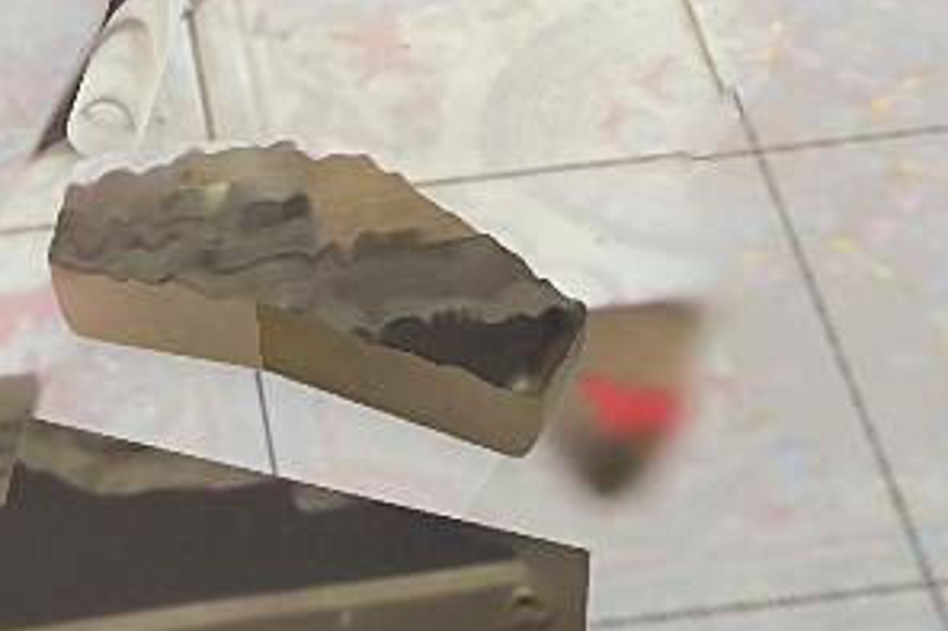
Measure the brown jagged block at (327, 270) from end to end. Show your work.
True size ≈ 28.2 cm
Edge pixels: (64, 197), (585, 342)
Apparent size = √((585 - 64)² + (342 - 197)²) = 541 px
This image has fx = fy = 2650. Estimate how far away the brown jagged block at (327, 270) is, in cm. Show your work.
Distance from the camera = focal length · true size / apparent size = 2650 · 28.2 / 541 = 138.1 cm
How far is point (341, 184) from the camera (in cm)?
139.0
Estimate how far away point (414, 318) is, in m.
1.311
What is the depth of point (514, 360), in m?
1.285
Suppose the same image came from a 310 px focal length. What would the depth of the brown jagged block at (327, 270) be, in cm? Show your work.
Distance from the camera = focal length · true size / apparent size = 310 · 28.2 / 541 = 16.2 cm
